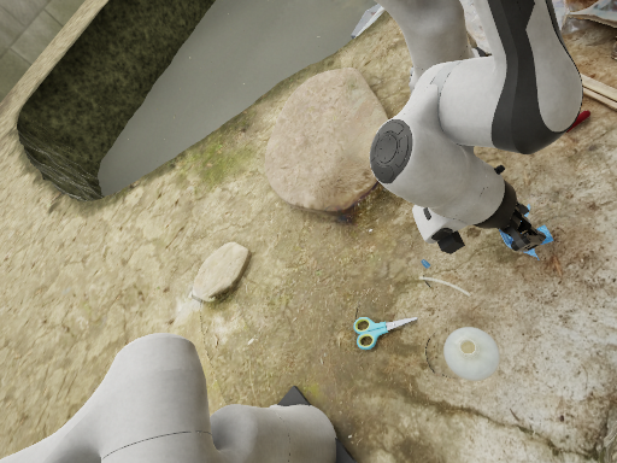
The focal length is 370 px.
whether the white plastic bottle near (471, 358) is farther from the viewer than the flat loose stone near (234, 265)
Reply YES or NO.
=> NO
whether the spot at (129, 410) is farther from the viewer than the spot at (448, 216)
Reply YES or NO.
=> NO
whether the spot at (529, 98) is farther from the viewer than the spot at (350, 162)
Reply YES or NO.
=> NO
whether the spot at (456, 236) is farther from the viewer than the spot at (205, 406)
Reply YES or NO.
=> YES
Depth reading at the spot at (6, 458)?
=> approximately 16 in
